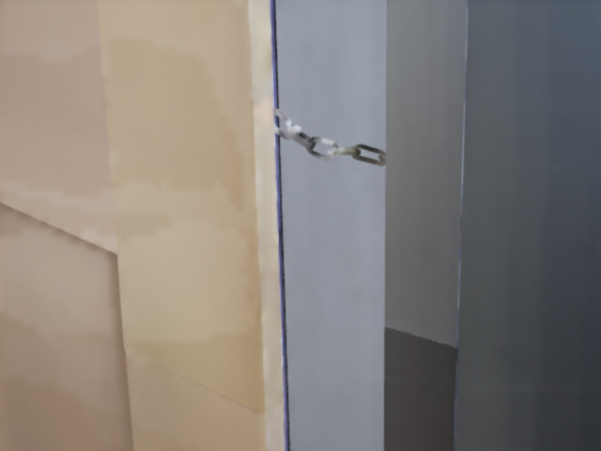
the point at <223, 343> range from camera: 100.4 centimeters
depth at the door chain at pixel <289, 129>: 113.4 centimeters
depth at the point at <541, 241>: 100.4 centimeters
depth to the point at <66, 421>: 118.2 centimeters
spatial distance the point at <14, 209> to the door chain at pixel <289, 129>: 19.0 centimeters
